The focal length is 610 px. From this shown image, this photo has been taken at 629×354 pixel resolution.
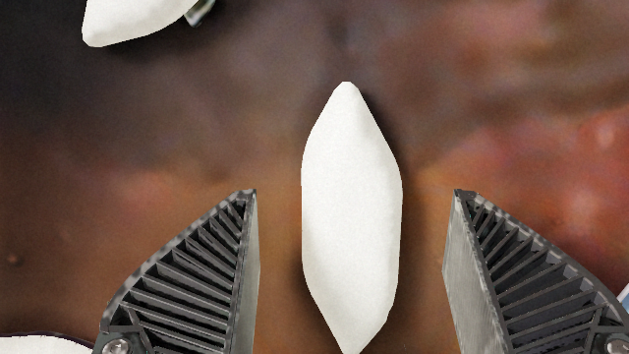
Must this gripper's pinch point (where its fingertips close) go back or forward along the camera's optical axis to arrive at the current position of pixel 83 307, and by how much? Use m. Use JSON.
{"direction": "forward", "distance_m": 0.025}

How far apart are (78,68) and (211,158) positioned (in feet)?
0.130

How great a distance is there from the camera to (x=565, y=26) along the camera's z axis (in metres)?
0.148

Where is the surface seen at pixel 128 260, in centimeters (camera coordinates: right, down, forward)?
(-5.2, 2.3, 17.0)

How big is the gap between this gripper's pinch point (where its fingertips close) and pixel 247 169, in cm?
3.2

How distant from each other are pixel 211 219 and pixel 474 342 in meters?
0.060

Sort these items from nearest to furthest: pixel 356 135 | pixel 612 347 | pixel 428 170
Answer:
pixel 612 347 → pixel 356 135 → pixel 428 170

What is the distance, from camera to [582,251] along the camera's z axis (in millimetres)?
170

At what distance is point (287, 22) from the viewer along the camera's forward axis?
0.148 meters

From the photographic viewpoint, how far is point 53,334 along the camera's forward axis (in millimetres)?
175

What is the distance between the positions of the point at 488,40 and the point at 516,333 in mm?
74

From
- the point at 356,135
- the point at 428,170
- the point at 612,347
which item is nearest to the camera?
the point at 612,347

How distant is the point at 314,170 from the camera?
0.146m

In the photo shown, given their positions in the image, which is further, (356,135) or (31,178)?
(31,178)

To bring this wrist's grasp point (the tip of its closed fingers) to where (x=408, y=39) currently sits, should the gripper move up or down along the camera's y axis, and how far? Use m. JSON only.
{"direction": "up", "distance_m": 0.044}

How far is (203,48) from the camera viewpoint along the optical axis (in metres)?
0.150

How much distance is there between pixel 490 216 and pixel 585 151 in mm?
45

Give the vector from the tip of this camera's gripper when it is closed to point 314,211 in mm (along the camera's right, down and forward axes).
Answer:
(-10, -2, -1)

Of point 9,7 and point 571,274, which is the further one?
point 9,7

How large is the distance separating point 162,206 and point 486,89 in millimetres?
90

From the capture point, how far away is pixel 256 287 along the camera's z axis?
5.62 inches

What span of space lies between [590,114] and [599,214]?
0.095 feet

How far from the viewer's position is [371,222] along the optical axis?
0.148 metres

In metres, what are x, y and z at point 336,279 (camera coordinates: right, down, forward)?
(0.006, 0.026, 0.153)

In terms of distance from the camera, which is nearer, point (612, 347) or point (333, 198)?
point (612, 347)

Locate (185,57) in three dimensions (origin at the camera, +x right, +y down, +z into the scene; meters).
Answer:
(-0.032, -0.029, 0.151)

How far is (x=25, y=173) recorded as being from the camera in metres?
0.161
